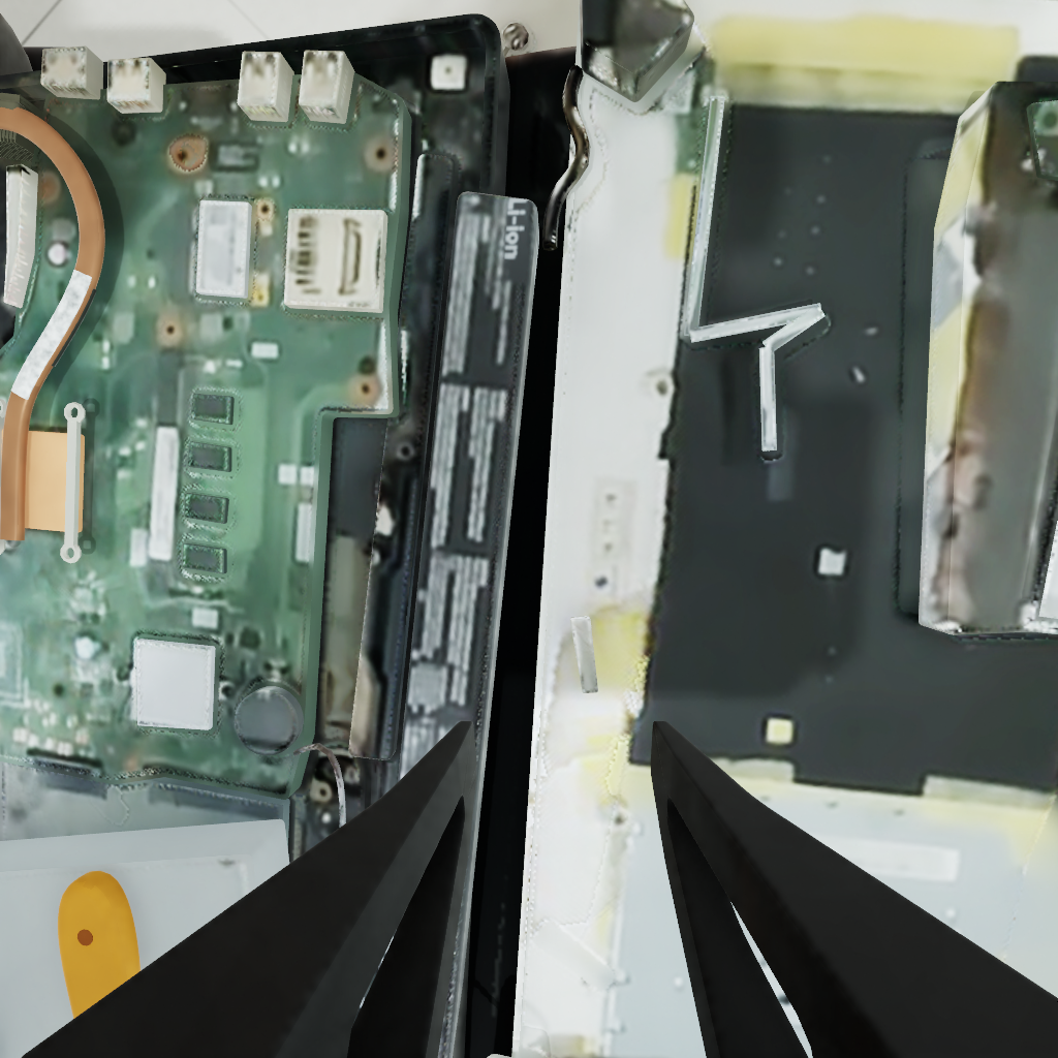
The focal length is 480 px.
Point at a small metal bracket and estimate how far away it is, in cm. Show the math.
Pixel: (584, 627)
Edges: (579, 615), (588, 693)
Size in pixels = √((588 − 579)² + (693 − 615)²) = 79 px
Actual size ≈ 2.2 cm
Depth = focal length × actual size / size in pixels = 480 × 2.2 / 79 = 13.4 cm
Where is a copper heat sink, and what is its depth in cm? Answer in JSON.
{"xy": [52, 471], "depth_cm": 14.3}
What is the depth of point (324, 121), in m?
0.133
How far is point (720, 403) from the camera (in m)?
0.136
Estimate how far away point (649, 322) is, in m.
0.136
